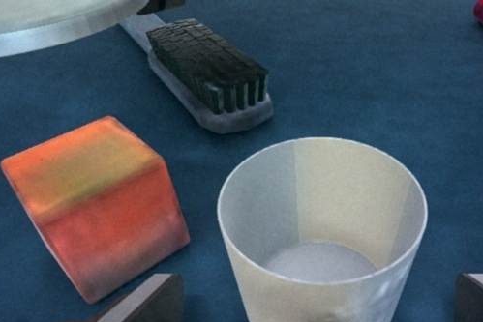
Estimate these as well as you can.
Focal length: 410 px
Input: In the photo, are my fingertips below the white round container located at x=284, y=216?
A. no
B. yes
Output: B.
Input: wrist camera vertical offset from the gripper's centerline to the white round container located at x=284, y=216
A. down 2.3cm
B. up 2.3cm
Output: B.
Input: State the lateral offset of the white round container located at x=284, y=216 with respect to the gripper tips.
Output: Left 1.1cm
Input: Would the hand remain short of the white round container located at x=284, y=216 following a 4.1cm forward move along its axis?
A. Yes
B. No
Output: B.
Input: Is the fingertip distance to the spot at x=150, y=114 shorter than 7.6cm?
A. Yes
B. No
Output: B.
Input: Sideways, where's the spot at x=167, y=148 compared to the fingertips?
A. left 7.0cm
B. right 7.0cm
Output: A.
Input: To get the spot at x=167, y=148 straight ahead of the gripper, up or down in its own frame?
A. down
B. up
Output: B.
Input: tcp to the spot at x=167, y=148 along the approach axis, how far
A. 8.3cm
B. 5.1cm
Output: A.
